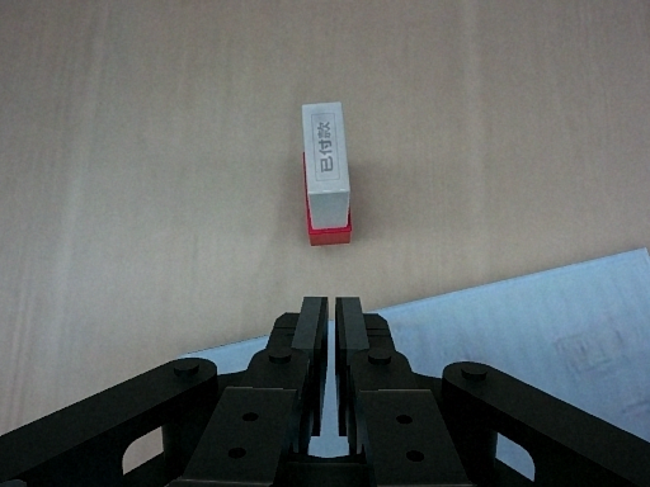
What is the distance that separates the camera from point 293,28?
0.282 metres

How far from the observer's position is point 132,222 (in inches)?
10.16

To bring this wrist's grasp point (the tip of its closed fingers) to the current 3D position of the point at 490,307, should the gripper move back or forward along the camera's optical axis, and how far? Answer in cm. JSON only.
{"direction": "forward", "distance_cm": 8.8}

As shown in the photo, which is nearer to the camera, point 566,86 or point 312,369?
point 312,369

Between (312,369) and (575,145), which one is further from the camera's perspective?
(575,145)

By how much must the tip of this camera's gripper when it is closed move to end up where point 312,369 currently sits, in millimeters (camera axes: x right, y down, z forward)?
(-4, 2, -32)

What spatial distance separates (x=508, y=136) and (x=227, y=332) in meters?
0.160

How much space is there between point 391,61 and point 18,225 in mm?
195

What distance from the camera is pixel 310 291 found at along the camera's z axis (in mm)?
249

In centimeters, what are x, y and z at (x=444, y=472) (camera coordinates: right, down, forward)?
(1.6, 3.0, 7.3)

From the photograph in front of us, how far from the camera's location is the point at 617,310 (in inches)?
9.49

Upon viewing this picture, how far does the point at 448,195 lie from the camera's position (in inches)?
10.19

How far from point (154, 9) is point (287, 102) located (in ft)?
0.288

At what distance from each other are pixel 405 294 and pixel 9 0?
25.3 cm

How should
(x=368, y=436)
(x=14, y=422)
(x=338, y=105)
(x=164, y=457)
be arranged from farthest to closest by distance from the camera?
1. (x=14, y=422)
2. (x=338, y=105)
3. (x=164, y=457)
4. (x=368, y=436)

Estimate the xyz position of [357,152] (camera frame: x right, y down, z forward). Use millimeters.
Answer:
(15, -43, 265)

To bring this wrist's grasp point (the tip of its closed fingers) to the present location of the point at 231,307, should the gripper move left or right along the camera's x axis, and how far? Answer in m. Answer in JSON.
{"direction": "left", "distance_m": 0.043}

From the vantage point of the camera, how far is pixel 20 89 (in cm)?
27.6

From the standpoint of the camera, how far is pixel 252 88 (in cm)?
27.4

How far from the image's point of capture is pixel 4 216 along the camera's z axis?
26.0 centimetres

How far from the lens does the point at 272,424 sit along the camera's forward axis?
0.084m

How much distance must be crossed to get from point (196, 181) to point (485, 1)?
17.3 centimetres

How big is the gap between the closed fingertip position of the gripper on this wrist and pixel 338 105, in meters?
0.087

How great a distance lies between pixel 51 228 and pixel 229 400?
0.204 meters

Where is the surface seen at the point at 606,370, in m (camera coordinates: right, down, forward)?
(0.118, 0.054, 0.234)

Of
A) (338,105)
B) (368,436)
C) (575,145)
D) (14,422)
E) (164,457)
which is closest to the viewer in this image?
(368,436)

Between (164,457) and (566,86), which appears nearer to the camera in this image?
(164,457)
